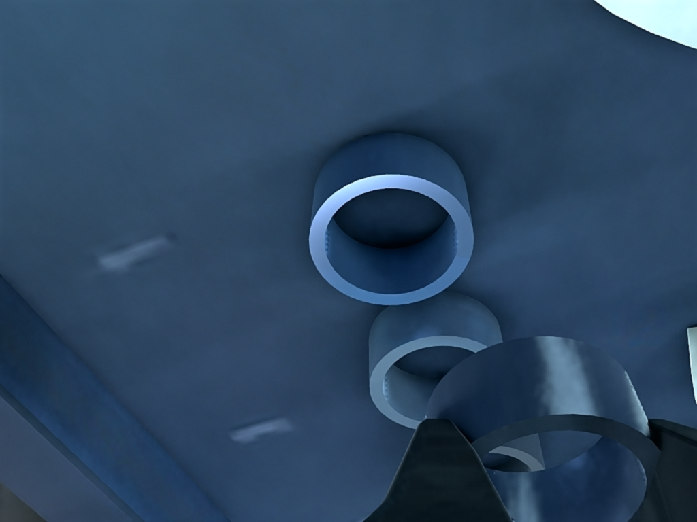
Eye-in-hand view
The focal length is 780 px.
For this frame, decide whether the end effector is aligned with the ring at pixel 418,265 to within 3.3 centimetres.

Yes.

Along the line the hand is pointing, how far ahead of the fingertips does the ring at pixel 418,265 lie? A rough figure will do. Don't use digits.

Four centimetres.

